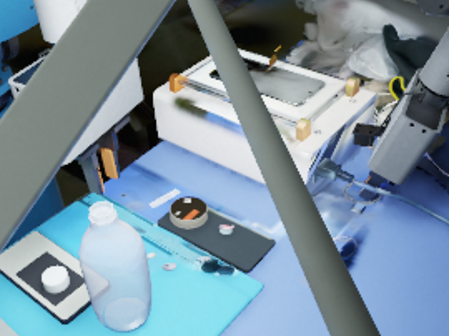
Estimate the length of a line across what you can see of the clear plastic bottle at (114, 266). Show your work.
Physical size: about 6.7 cm
Opposite edges: (81, 273), (147, 260)
Apparent size = sqrt((147 - 81)^2 + (273 - 260)^2) = 67 px
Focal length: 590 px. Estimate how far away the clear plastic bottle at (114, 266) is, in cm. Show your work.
Distance = focal length * physical size / apparent size = 590 * 6.7 / 67 = 59.0 cm
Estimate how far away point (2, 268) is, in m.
0.72
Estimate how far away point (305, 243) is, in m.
0.17
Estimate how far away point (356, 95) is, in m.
0.83
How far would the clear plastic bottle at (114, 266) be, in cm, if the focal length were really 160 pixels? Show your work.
Distance = focal length * physical size / apparent size = 160 * 6.7 / 67 = 16.0 cm
